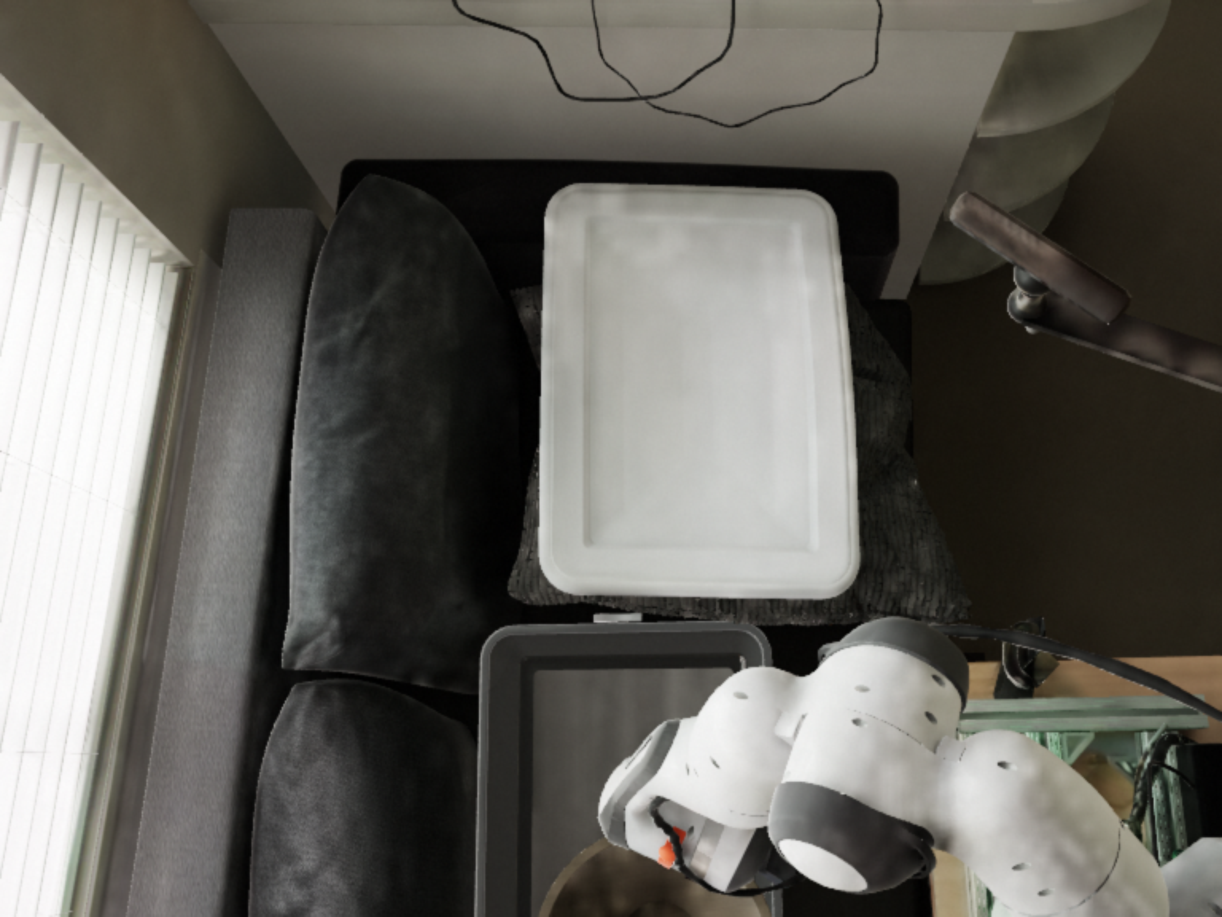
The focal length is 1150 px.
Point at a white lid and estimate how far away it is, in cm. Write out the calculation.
Location: (705, 451)
Edges: (699, 186), (699, 597)
Size in pixels = 597 - 186 = 411 px
Real size ≈ 58.0 cm
Depth = focal length × real size / size in pixels = 1150 × 58.0 / 411 = 162.3 cm
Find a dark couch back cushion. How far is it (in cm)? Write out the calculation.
Location: (401, 500)
Edges: (400, 681), (424, 191)
Size in pixels = √((424 - 400)² + (681 - 191)²) = 491 px
Real size ≈ 66.3 cm
Depth = focal length × real size / size in pixels = 1150 × 66.3 / 491 = 155.3 cm
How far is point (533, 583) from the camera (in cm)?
152.0
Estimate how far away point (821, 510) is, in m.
1.490
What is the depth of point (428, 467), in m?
1.494
